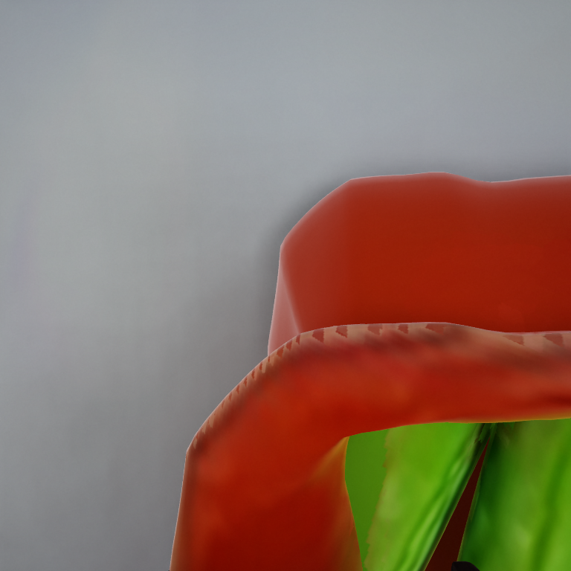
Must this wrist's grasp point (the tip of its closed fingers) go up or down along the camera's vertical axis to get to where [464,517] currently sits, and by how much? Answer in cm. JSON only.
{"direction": "down", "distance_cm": 2.4}

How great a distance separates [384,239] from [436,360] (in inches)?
2.13

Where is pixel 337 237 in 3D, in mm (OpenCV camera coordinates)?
(12, -11, 151)

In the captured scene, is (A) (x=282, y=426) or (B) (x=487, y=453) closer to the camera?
(A) (x=282, y=426)

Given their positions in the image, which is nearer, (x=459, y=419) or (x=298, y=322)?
(x=459, y=419)

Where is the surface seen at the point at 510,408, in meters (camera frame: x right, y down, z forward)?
(0.033, 0.018, 0.092)

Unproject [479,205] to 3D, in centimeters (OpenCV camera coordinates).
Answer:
(4.6, -1.9, 15.1)

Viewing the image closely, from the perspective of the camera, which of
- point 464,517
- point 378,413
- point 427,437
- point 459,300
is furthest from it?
point 464,517

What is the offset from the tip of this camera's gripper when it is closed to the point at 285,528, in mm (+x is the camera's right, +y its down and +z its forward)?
(-5, -15, -9)

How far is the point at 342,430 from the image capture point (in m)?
0.092

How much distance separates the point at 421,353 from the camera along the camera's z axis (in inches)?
3.74

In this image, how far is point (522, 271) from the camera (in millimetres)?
131

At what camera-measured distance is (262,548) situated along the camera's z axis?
0.096 m

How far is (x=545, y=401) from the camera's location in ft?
0.302

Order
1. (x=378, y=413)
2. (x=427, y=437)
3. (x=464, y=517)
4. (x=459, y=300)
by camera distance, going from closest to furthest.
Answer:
1. (x=378, y=413)
2. (x=459, y=300)
3. (x=427, y=437)
4. (x=464, y=517)

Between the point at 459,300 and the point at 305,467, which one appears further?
the point at 459,300

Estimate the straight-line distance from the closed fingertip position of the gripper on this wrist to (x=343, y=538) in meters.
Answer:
0.010

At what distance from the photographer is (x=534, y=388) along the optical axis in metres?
0.092

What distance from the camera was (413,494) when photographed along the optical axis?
166 millimetres

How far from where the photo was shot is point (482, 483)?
18.0cm

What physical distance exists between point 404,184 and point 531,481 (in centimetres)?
8.3

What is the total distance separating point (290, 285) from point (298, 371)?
0.060 meters

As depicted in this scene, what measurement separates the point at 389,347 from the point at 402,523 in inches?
3.54

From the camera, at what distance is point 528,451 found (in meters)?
0.165

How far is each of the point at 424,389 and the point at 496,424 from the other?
9.8cm

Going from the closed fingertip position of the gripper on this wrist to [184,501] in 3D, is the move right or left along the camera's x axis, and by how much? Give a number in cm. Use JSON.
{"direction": "left", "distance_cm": 2.1}

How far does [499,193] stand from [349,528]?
0.295 ft
